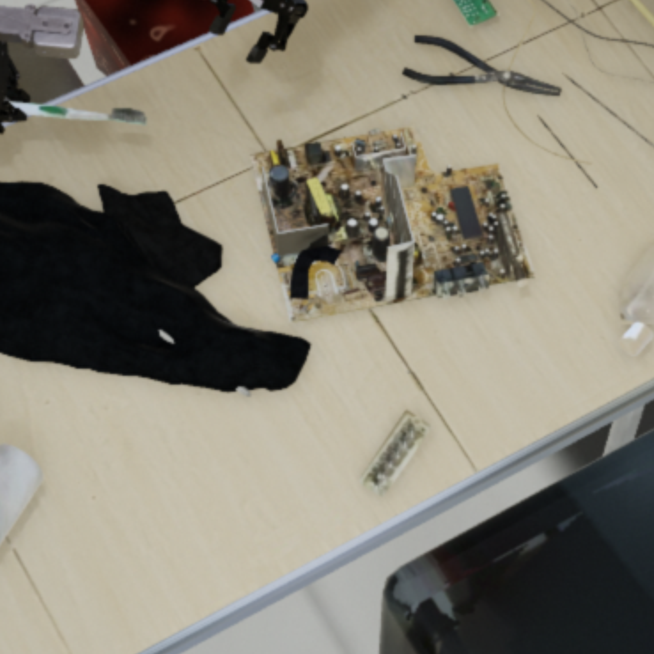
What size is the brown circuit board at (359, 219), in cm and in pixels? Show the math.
True size ≈ 25.8 cm
Edges: (269, 233), (510, 198)
Apparent size = sqrt((510 - 269)^2 + (233 - 198)^2) = 244 px
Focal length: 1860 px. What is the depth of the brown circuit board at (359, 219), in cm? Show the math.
Depth = focal length * true size / apparent size = 1860 * 25.8 / 244 = 196.7 cm
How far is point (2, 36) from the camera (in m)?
1.720
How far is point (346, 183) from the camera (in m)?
1.941
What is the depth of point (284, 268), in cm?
188.8
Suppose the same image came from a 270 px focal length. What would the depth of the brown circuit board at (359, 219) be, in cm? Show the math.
Depth = focal length * true size / apparent size = 270 * 25.8 / 244 = 28.5 cm
